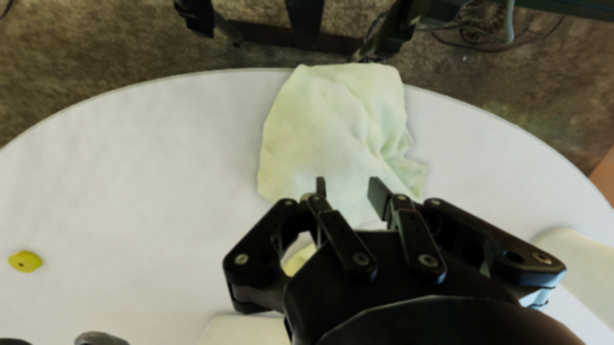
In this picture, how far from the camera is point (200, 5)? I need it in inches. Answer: 8.1 in
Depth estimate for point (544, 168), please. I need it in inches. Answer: 8.9 in
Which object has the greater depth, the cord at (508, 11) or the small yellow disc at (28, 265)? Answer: The small yellow disc
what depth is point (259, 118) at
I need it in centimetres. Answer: 21.0 cm
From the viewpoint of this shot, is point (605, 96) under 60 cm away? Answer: Nope
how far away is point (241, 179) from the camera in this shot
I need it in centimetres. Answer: 24.0 cm
